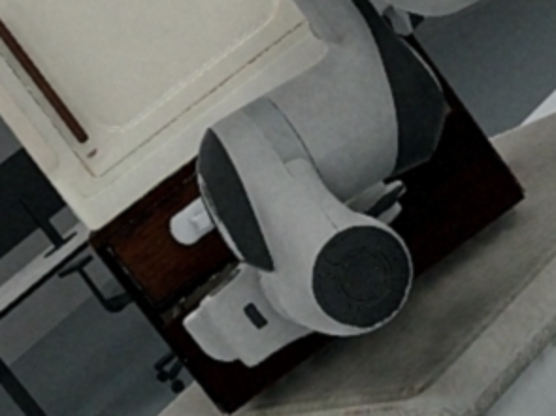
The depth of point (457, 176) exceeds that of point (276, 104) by 25.5 cm.
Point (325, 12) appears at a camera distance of 93.2 cm.
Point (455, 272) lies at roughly 119.1 cm from the camera.
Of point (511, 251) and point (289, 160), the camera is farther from point (511, 251).
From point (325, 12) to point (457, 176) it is 30.3 cm.
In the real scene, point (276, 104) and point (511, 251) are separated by 30.4 cm, point to point.
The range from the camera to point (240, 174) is 91.2 cm.
